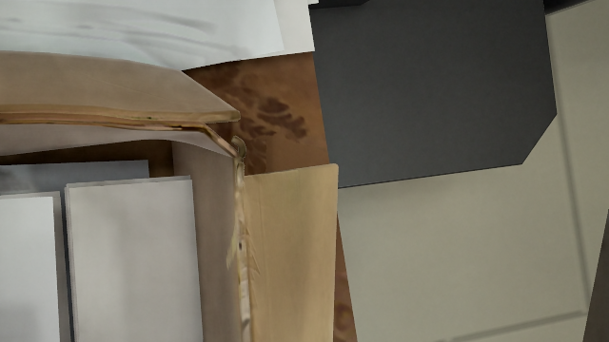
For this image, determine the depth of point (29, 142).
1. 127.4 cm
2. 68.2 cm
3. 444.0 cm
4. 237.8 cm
2.

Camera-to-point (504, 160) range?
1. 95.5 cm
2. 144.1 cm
2.

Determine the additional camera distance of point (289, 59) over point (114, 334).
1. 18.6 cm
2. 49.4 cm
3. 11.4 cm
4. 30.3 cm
3.

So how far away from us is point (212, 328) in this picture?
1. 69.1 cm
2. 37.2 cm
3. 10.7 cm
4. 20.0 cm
1.

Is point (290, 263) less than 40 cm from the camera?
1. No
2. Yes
1.

